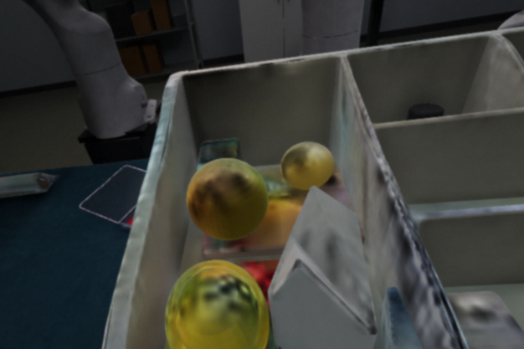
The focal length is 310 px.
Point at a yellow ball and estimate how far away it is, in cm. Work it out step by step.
Location: (211, 197)
Edge pixels: (186, 199), (268, 199)
Apparent span = 268 − 186 = 82 px
Actual span ≈ 3.2 cm
Depth = focal length × actual span ÷ apparent span = 310 × 3.2 ÷ 82 = 12.1 cm
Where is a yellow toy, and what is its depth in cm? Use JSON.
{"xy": [202, 339], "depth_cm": 6.7}
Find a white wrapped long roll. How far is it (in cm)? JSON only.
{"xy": [37, 185], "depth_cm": 56.2}
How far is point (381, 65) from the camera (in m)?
0.15
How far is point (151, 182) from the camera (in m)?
0.11
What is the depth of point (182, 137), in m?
0.15
